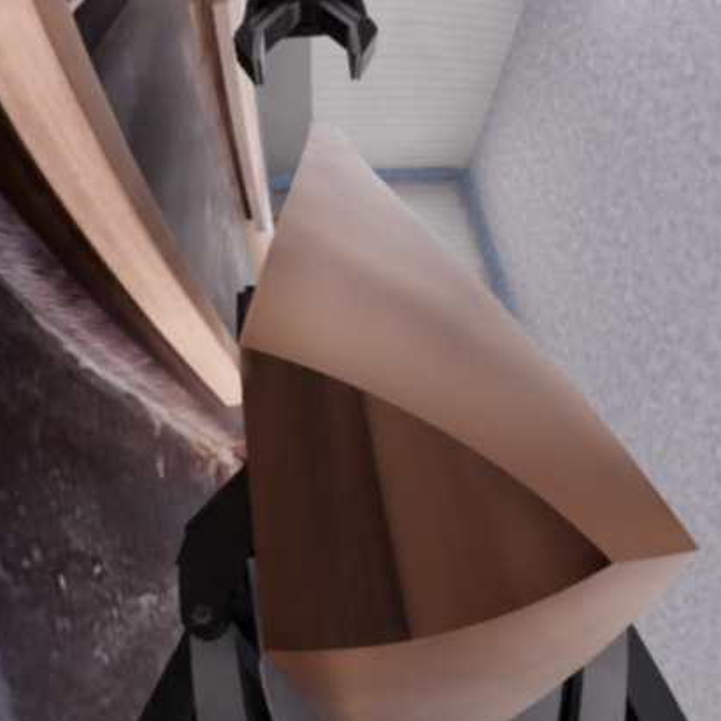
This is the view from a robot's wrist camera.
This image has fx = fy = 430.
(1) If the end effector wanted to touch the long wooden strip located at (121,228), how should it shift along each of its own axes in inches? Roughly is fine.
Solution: Left 5 inches, up 1 inch, forward 4 inches.
